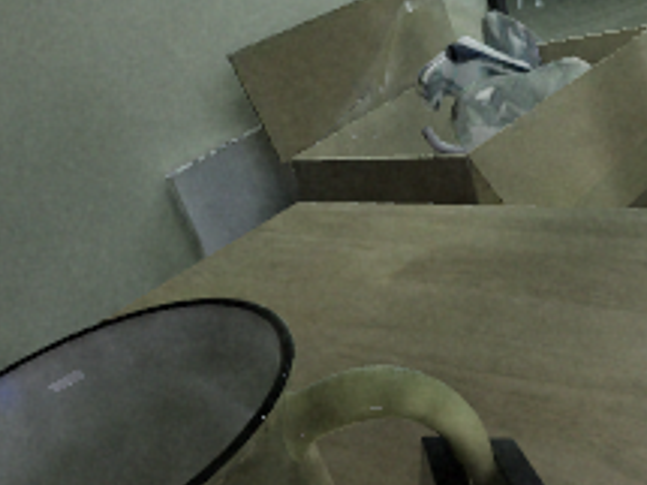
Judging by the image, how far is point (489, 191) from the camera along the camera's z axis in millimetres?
1433

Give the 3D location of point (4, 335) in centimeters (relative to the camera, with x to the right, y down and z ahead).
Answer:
(-68.1, 20.5, 154.8)

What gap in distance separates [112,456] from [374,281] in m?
0.36

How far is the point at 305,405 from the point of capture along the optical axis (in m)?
0.14

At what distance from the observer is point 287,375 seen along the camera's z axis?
0.428ft

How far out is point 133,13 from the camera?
1722 mm

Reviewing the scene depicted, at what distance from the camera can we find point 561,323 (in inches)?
15.61

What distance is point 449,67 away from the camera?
174.8 centimetres

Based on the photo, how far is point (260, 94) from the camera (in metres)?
1.81

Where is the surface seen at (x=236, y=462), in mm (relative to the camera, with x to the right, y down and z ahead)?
(-14, 35, 113)

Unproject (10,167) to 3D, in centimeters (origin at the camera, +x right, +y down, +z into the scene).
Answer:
(-64.9, -14.6, 155.6)

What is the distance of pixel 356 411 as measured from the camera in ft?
0.45

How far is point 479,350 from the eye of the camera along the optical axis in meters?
0.40
